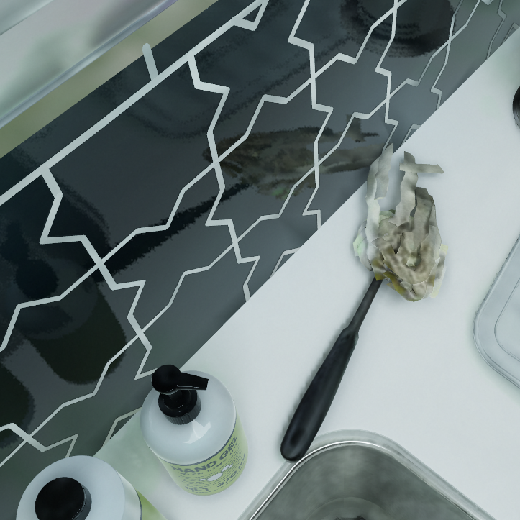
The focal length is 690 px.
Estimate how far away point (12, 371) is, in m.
0.436
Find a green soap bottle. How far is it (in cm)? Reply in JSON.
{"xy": [213, 467], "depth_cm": 51.5}
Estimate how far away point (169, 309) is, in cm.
55.5
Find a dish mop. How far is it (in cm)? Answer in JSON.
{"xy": [388, 239], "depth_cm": 67.4}
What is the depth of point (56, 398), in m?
0.494
